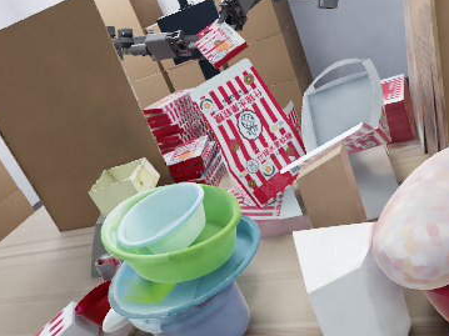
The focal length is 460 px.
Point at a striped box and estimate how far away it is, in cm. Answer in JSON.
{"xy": [239, 106], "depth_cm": 121.7}
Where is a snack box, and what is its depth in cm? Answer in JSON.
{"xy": [224, 46], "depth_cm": 151.4}
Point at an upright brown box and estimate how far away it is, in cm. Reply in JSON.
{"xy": [327, 177], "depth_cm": 94.4}
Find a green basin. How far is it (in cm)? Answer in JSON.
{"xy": [215, 251], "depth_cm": 87.6}
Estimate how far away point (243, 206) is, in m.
1.332
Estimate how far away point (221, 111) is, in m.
1.196
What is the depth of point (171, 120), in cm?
181.7
